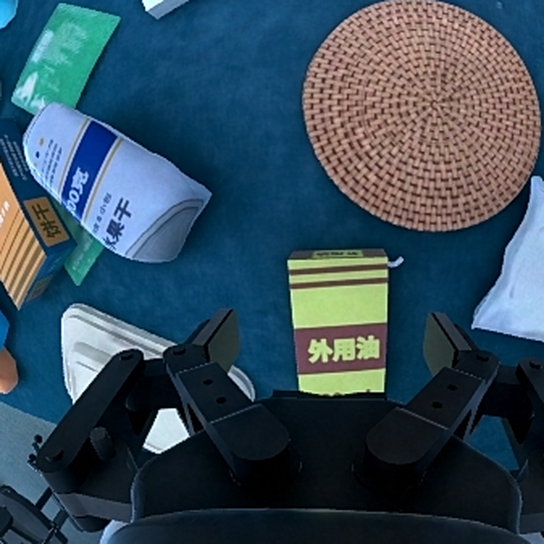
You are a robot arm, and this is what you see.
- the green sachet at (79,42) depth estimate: 0.152 meters
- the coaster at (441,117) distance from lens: 0.171 meters
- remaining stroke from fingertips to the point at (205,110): 0.070 meters
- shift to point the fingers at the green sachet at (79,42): Left: 0.193 meters, up: 0.197 meters
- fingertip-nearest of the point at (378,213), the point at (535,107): The point at (378,213)
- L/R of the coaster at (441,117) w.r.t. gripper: Right
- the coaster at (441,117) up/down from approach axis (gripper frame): Up: 0.108 meters
